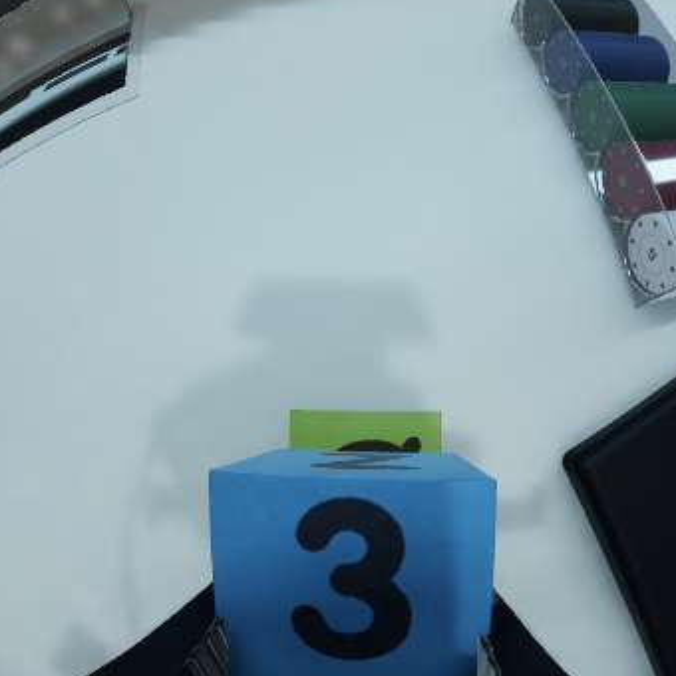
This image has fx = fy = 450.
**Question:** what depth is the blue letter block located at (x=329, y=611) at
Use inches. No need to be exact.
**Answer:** 3in

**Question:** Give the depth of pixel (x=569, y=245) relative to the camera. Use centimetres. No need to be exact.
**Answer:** 20cm

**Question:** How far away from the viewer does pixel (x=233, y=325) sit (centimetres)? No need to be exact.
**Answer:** 21cm

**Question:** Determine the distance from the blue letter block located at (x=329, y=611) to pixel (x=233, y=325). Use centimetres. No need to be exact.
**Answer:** 16cm

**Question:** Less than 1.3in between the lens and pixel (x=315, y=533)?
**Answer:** no

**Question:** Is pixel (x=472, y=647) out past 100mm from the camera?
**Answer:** no

